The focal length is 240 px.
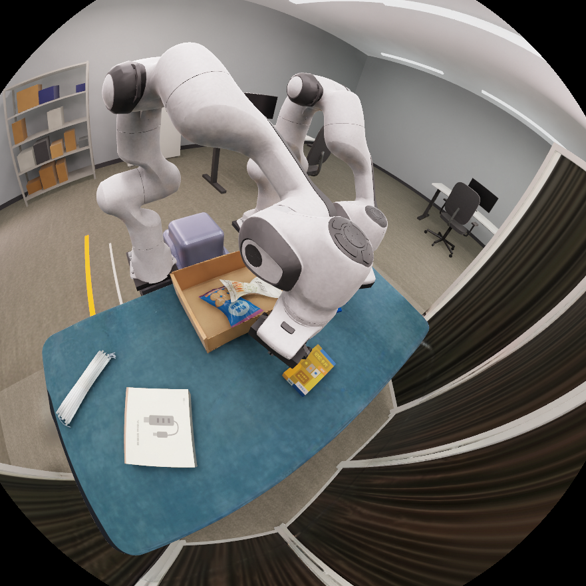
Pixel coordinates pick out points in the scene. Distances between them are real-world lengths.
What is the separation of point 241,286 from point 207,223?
1.332 feet

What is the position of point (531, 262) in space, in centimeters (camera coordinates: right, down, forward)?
(96.6, -11.6, 61.5)

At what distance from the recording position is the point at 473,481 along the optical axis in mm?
317

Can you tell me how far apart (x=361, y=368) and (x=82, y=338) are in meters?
0.916

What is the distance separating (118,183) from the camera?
44.1cm

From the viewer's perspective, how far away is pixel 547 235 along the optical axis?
20.86 inches

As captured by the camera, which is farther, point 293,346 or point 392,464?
point 392,464

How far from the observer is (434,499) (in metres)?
0.372

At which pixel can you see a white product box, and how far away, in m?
(169, 410), 0.471 m

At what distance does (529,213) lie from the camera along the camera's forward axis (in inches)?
23.89

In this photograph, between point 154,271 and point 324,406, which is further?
point 154,271

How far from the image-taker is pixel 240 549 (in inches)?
22.59

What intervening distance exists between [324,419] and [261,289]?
18.45 inches

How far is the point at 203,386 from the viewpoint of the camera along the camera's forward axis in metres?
0.582

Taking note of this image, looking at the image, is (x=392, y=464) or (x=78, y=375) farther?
(x=392, y=464)

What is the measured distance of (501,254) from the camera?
2.539ft

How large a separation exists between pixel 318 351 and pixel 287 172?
536 mm

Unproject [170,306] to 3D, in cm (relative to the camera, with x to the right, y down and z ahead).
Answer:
(-39.9, 4.7, 70.7)
